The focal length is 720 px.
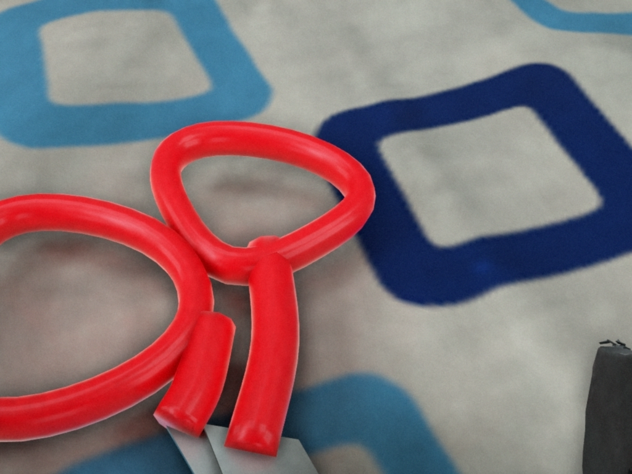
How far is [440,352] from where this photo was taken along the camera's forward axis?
0.09m

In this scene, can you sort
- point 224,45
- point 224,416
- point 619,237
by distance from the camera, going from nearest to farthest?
point 224,416, point 619,237, point 224,45

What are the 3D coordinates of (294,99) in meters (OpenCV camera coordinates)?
(-0.004, -0.024, 0.127)

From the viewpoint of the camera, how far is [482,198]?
0.364ft

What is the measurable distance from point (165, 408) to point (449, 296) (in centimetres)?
4.2

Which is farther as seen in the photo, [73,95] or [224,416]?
[73,95]

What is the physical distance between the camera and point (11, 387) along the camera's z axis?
8.6 cm

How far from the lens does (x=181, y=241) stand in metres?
0.09

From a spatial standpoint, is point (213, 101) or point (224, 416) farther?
point (213, 101)

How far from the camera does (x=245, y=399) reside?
0.08m

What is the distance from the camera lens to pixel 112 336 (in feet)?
0.30

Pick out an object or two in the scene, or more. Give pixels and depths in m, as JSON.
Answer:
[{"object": "red handled scissors", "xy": [196, 345], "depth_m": 0.080}]

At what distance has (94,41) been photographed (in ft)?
0.43

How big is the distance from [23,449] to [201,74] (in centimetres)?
7.3

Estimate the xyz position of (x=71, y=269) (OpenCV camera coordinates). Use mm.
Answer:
(-33, 4, 97)

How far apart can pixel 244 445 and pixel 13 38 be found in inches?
3.74

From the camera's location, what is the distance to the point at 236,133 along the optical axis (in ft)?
0.34

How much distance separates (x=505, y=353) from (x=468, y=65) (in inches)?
2.53
